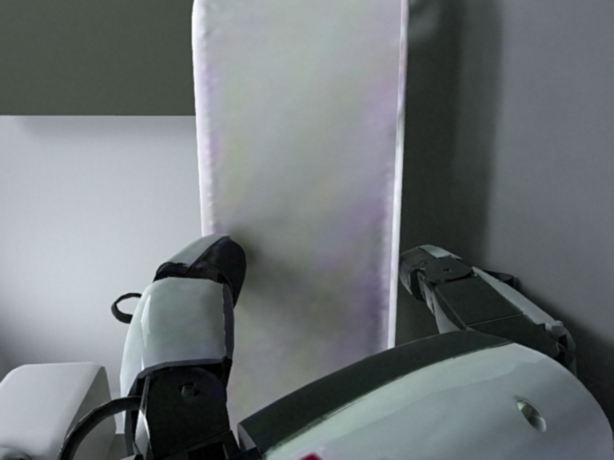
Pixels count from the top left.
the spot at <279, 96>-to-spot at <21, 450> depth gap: 342 mm.
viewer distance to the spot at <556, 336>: 114 mm.
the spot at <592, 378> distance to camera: 124 mm.
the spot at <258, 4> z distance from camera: 181 mm.
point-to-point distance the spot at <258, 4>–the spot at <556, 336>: 160 mm.
